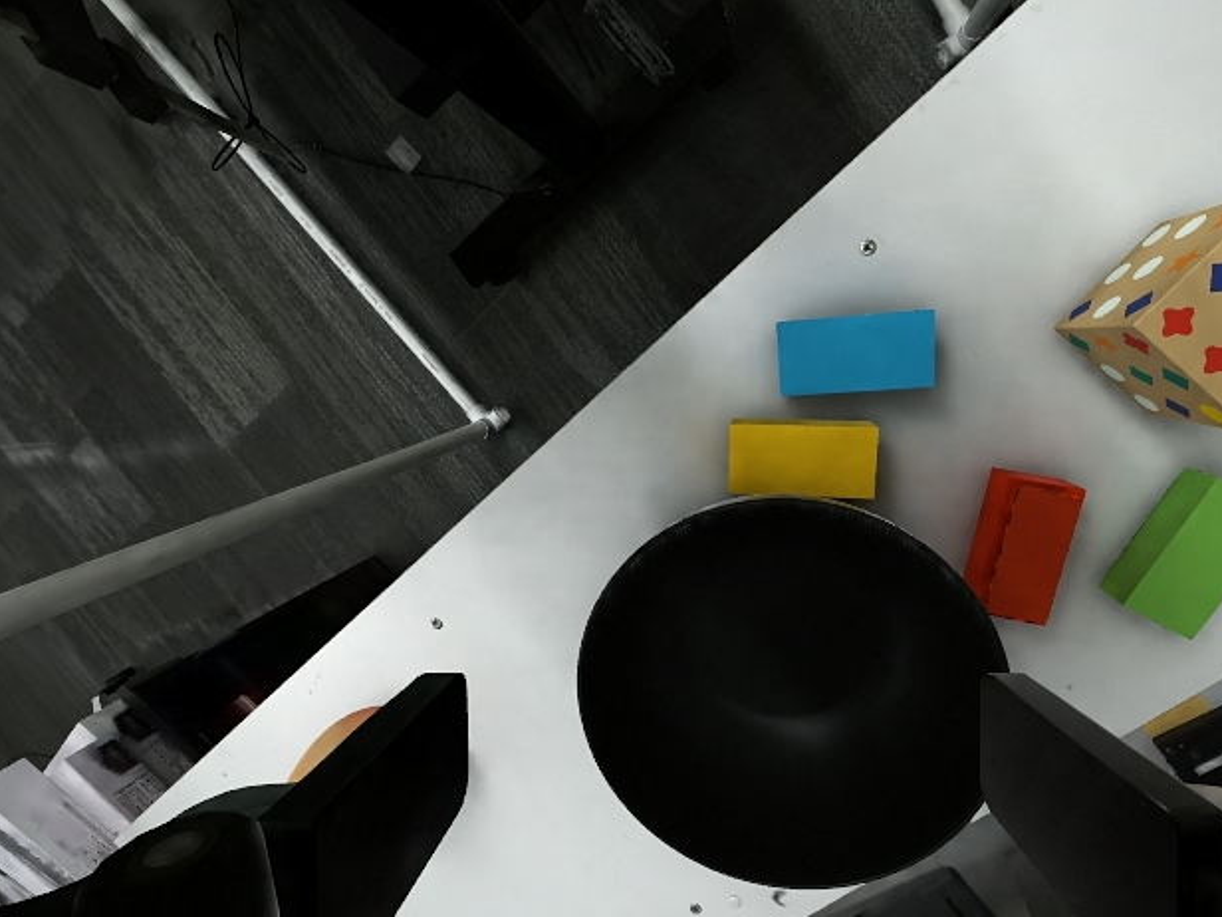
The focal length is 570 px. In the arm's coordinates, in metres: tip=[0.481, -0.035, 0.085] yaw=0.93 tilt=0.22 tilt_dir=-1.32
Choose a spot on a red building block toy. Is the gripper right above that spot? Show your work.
Red building block toy: pixel (1010, 526)
Where the gripper would land: (746, 502)
Offset right in the picture ≈ 0.113 m
Offset up in the picture ≈ -0.014 m
Picture right, in the arm's axes = (cos(yaw), sin(yaw)) = (cos(0.93), sin(0.93)) = (0.598, 0.802)
Picture up, in the arm's axes = (-sin(yaw), cos(yaw)) = (-0.802, 0.598)
Move = offset right · picture right + offset up · picture up = 0.113 · (0.598, 0.802) + (-0.014) · (-0.802, 0.598) = (0.079, 0.082) m
New position = tip + move = (0.481, -0.035) + (0.079, 0.082) = (0.560, 0.047) m
Distance to move = √(0.079² + 0.082²) = 0.114 m
Lined up (within 0.02 m)? 0.114 ≥ 0.02, so no
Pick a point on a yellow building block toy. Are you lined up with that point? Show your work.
Yellow building block toy: pixel (792, 457)
Where the gripper would land: (746, 502)
Offset right in the picture ≈ 0.020 m
Offset up in the picture ≈ 0.014 m
Picture right, in the arm's axes = (cos(yaw), sin(yaw)) = (cos(0.93), sin(0.93)) = (0.598, 0.802)
Picture up, in the arm's axes = (-sin(yaw), cos(yaw)) = (-0.802, 0.598)
Move = offset right · picture right + offset up · picture up = 0.020 · (0.598, 0.802) + 0.014 · (-0.802, 0.598) = (0.001, 0.024) m
New position = tip + move = (0.481, -0.035) + (0.001, 0.024) = (0.482, -0.011) m
Distance to move = √(0.001² + 0.024²) = 0.024 m
Lined up (within 0.02 m)? 0.024 ≥ 0.02, so no
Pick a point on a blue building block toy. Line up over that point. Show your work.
Blue building block toy: pixel (897, 340)
Where the gripper would land: (746, 502)
Offset right in the picture ≈ 0.062 m
Offset up in the picture ≈ 0.065 m
Picture right, in the arm's axes = (cos(yaw), sin(yaw)) = (cos(0.93), sin(0.93)) = (0.598, 0.802)
Picture up, in the arm's axes = (-sin(yaw), cos(yaw)) = (-0.802, 0.598)
Move = offset right · picture right + offset up · picture up = 0.062 · (0.598, 0.802) + 0.065 · (-0.802, 0.598) = (-0.015, 0.089) m
New position = tip + move = (0.481, -0.035) + (-0.015, 0.089) = (0.466, 0.054) m
Distance to move = √((-0.015)² + 0.089²) = 0.090 m
Lined up before moving (within 0.02 m)? 0.090 ≥ 0.02, so no
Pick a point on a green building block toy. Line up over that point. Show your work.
Green building block toy: pixel (1195, 556)
Where the gripper would land: (746, 502)
Offset right in the picture ≈ 0.185 m
Offset up in the picture ≈ -0.024 m
Picture right, in the arm's axes = (cos(yaw), sin(yaw)) = (cos(0.93), sin(0.93)) = (0.598, 0.802)
Picture up, in the arm's axes = (-sin(yaw), cos(yaw)) = (-0.802, 0.598)
Move = offset right · picture right + offset up · picture up = 0.185 · (0.598, 0.802) + (-0.024) · (-0.802, 0.598) = (0.130, 0.134) m
New position = tip + move = (0.481, -0.035) + (0.130, 0.134) = (0.611, 0.099) m
Distance to move = √(0.130² + 0.134²) = 0.187 m
Lined up before moving (within 0.02 m)? 0.187 ≥ 0.02, so no
